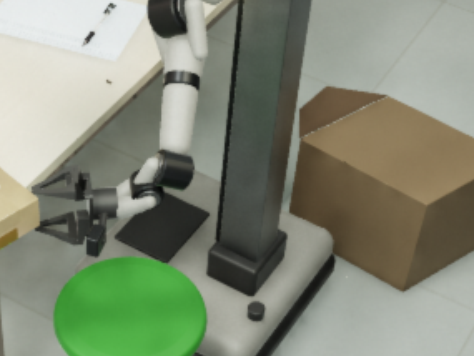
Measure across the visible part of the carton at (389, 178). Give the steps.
Physical span ≈ 42.1 cm
Edge pixels: (349, 262), (422, 113)
Apparent span = √((422 - 349)² + (262 - 113)²) = 166 px
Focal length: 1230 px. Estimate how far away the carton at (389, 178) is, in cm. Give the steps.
Depth = focal length · physical span / apparent span = 1230 · 42.1 / 166 = 311.9 cm
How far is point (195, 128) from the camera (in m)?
3.50
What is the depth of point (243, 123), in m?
2.53
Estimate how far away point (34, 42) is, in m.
2.54
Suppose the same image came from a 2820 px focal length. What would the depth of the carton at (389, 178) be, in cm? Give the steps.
Depth = focal length · physical span / apparent span = 2820 · 42.1 / 166 = 715.2 cm
